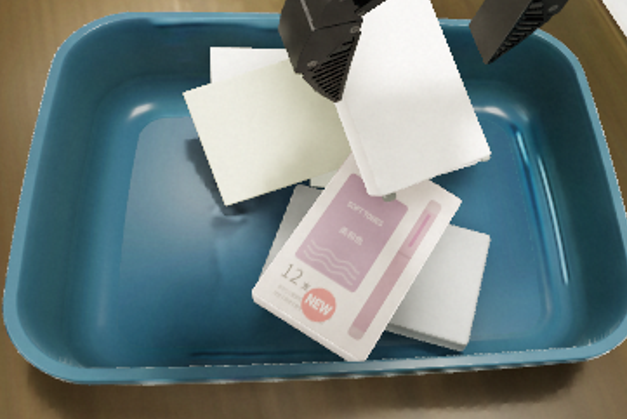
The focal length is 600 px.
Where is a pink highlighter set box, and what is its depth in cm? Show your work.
Location: (369, 273)
Edge pixels: (305, 217), (411, 285)
Size in the image = sqrt((411 - 305)**2 + (285 - 217)**2) = 126 px
Real size ~ 7.5 cm
Depth = focal length * real size / size in the image = 600 * 7.5 / 126 = 35.7 cm
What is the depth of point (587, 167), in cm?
39.9
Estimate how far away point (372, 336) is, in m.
0.34
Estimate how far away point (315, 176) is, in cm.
40.0
